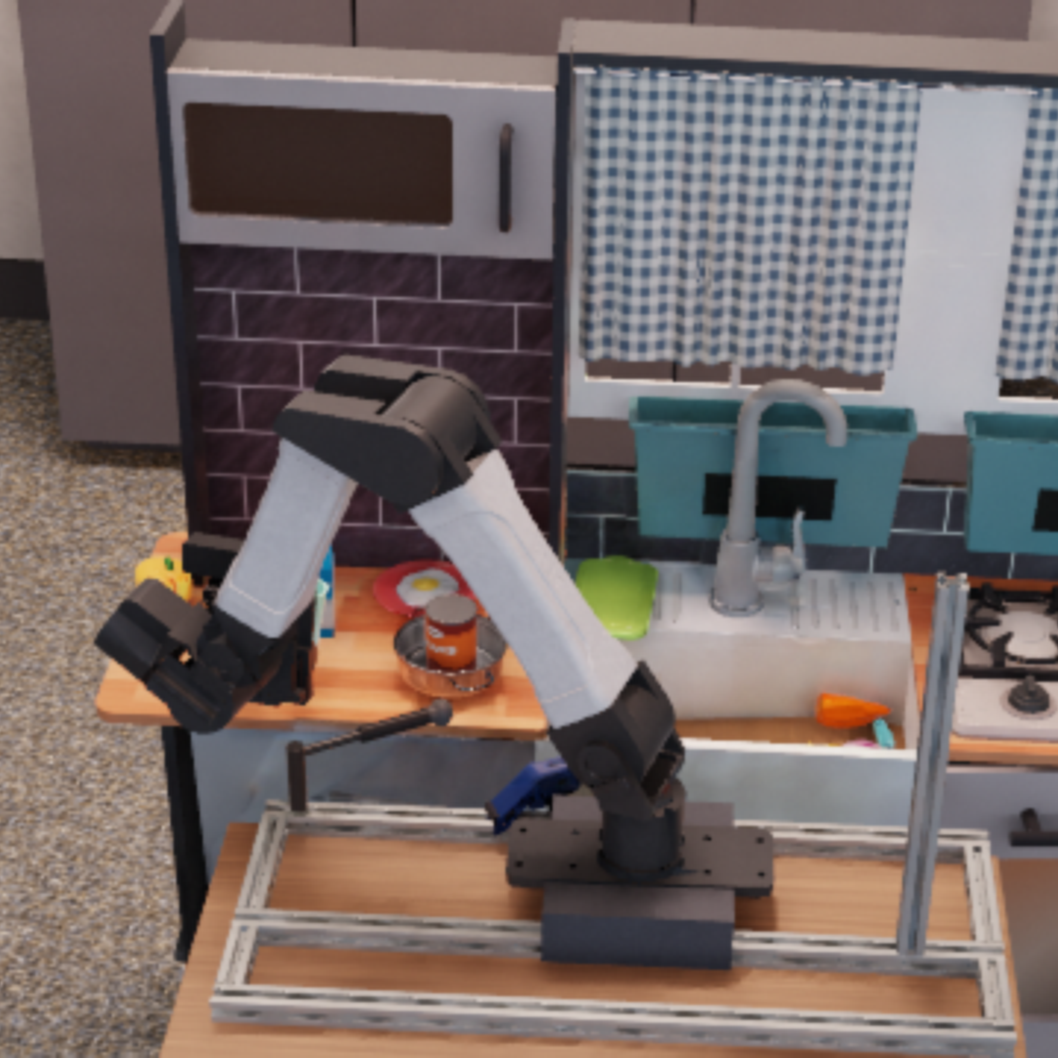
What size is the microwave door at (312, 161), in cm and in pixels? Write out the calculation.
Real span ≈ 31.5 cm
Opposite edges: (173, 155), (555, 173)
Span in pixels = √((555 − 173)² + (173 − 155)²) = 382 px
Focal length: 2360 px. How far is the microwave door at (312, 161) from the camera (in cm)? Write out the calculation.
Distance = focal length × real span / span in pixels = 2360 × 31.5 / 382 = 194.6 cm
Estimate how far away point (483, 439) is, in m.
1.664
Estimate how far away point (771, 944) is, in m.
1.738
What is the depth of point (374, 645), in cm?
208.8
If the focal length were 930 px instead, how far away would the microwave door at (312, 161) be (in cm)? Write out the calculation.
Distance = focal length × real span / span in pixels = 930 × 31.5 / 382 = 76.7 cm
